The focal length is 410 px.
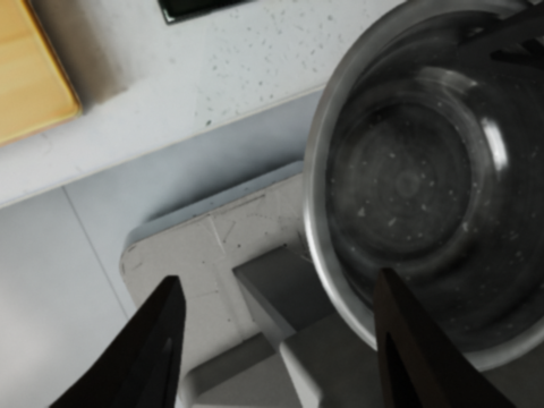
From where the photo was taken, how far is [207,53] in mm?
253

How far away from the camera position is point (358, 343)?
1.319 feet

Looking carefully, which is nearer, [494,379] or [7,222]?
[494,379]

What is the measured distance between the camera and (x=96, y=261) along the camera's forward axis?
975mm

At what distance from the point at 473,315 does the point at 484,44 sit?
137mm

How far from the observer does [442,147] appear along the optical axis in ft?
0.814

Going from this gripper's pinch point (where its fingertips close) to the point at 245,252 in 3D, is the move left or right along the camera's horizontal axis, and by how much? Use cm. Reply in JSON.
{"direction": "left", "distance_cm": 5.5}

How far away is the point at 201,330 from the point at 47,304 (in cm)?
39.5

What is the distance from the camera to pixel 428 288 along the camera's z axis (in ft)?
0.800

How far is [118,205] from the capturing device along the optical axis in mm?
978

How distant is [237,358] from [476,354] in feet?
2.149

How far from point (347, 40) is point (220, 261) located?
601 mm

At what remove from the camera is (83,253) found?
965 millimetres

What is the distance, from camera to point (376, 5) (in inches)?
11.17

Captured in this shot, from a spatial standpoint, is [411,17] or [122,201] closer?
[411,17]

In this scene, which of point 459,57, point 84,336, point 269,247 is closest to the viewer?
point 459,57

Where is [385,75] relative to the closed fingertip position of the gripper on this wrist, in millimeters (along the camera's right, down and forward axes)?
(61, -92, 117)

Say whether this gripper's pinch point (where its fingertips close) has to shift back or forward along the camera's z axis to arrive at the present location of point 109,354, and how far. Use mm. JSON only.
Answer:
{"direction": "back", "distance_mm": 30}

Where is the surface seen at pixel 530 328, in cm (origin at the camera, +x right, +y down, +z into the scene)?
(13.0, 6.2, 20.4)

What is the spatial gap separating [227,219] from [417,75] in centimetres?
61.1

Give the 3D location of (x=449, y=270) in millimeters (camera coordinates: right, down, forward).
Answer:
(109, 41, 251)

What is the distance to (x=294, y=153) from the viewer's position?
3.591 ft

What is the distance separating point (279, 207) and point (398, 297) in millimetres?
751

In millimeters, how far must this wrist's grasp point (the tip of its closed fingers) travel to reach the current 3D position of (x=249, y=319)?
768

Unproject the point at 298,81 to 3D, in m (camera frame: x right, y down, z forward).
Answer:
(0.018, -0.081, 0.272)

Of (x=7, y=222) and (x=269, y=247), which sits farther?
(x=7, y=222)

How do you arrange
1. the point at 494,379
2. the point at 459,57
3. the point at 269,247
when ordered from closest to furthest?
the point at 459,57, the point at 494,379, the point at 269,247
